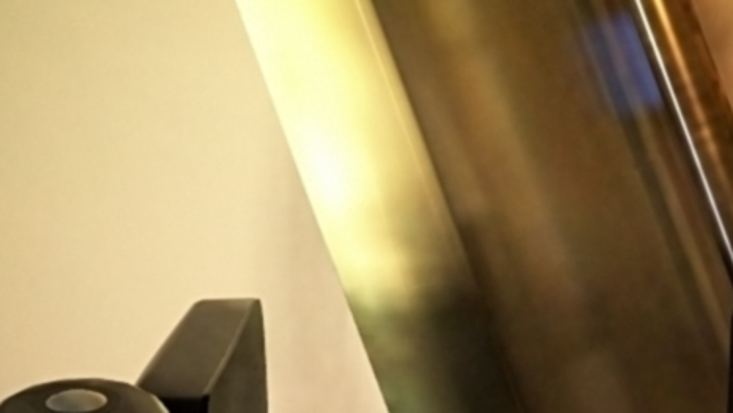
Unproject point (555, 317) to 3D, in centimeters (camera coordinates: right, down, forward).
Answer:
(2.9, 1.7, 19.7)

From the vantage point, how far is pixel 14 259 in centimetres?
42.8

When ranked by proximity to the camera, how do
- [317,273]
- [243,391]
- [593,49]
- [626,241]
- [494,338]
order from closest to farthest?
[243,391] → [494,338] → [626,241] → [593,49] → [317,273]

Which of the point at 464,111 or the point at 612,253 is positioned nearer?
the point at 464,111

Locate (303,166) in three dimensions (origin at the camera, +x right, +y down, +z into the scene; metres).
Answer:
(-0.009, -0.006, 0.179)

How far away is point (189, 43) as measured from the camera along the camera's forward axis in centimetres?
39.3

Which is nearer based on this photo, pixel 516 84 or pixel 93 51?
pixel 516 84

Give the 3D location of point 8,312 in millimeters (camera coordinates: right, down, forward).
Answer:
(-117, 35, 432)

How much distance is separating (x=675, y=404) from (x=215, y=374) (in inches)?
6.20

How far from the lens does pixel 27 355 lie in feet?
1.41

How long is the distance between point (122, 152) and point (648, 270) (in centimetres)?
20.0

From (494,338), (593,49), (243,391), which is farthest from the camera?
(593,49)

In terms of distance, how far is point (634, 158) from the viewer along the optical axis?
284mm

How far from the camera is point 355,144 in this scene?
0.575 feet

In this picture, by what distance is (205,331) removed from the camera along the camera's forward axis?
11.7 centimetres

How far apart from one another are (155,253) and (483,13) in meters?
0.21

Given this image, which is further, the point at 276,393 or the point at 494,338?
the point at 276,393

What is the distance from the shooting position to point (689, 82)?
24.8 cm

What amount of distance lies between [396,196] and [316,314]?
21.8 centimetres

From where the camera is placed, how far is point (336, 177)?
0.18 m

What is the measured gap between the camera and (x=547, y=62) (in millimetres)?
245

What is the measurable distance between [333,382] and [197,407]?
0.969ft

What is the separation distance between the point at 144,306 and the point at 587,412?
0.24m
